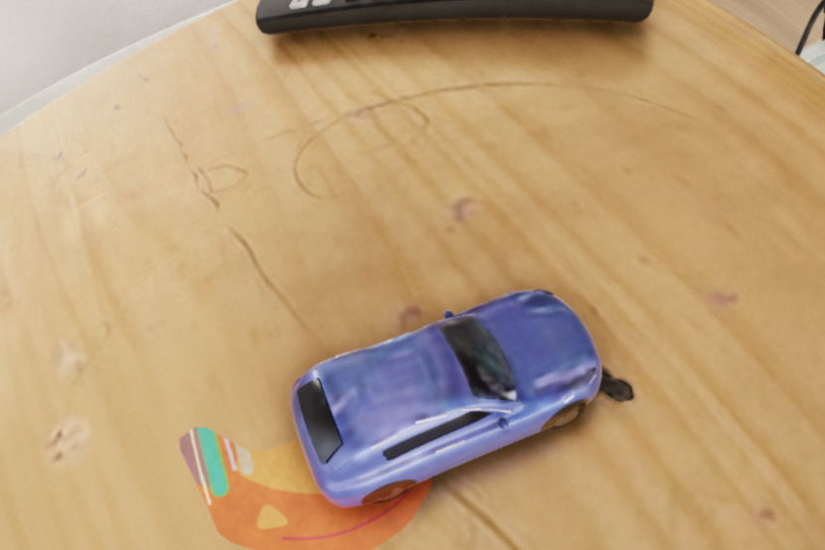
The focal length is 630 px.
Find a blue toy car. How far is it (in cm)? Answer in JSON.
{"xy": [394, 428], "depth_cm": 12.1}
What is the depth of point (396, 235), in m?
0.175
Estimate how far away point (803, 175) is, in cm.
16.6
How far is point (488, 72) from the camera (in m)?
0.207
